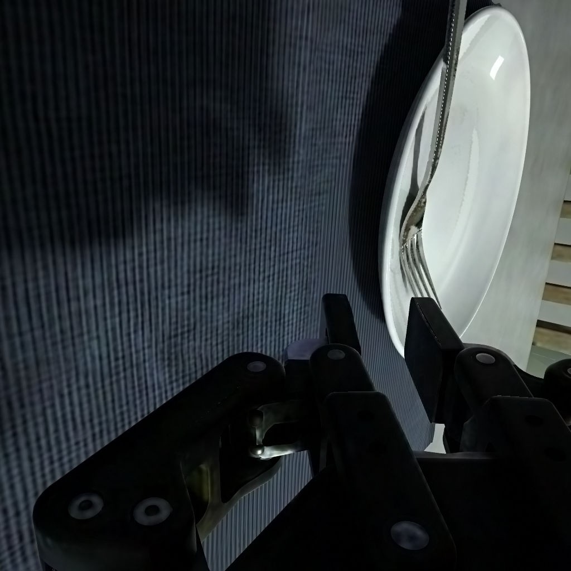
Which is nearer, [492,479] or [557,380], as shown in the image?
[492,479]

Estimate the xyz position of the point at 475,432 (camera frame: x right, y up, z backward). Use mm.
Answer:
(43, -34, -124)

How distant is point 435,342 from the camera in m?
0.139

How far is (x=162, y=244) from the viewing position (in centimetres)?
17.0

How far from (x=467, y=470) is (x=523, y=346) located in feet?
2.142

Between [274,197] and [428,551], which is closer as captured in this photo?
[428,551]

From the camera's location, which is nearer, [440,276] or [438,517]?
[438,517]

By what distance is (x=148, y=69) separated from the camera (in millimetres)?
151

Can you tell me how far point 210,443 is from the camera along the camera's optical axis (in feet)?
0.333

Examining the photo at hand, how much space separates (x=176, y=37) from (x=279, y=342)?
0.422ft

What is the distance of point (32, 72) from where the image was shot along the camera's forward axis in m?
0.126

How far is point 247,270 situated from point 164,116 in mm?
68

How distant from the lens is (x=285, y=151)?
20.7 cm

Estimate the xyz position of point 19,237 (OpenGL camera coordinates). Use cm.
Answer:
(-6.5, 1.2, -13.4)

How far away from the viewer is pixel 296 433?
123mm

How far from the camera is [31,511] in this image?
156mm

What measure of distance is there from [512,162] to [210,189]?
270 millimetres
